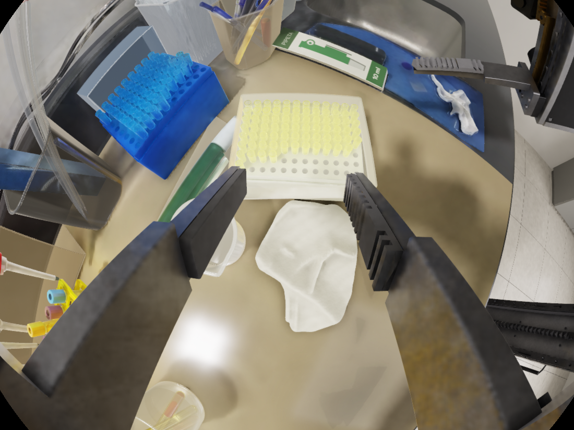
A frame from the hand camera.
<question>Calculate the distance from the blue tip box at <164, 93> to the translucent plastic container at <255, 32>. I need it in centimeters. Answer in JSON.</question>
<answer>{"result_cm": 13.8}</answer>
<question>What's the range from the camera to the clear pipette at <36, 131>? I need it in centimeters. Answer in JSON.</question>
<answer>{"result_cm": 10.5}</answer>
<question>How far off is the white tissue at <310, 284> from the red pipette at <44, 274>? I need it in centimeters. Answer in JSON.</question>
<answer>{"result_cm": 31.4}</answer>
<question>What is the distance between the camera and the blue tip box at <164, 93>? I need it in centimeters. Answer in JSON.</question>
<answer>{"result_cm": 19.6}</answer>
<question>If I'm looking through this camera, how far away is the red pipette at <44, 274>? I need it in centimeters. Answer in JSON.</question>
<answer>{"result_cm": 16.3}</answer>
